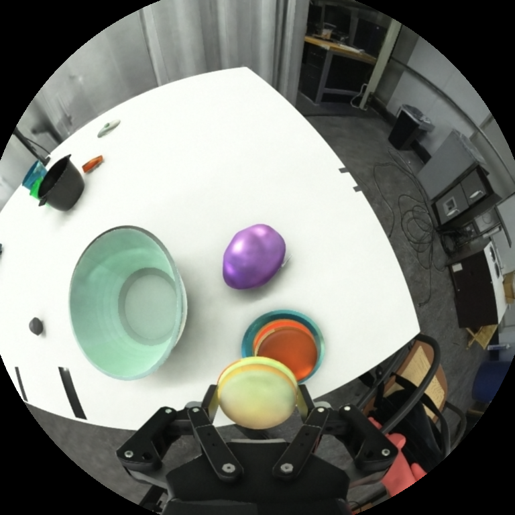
the shiny purple ovoid at [247, 253] lateral side relative to the gripper:
left
the green bowl at [147, 314] lateral side relative to the gripper:
left
camera-to-green bowl at [147, 314] distance:
21.8 cm
the shiny purple ovoid at [247, 253] above/below tool axis (wrist cam):
up by 12.8 cm
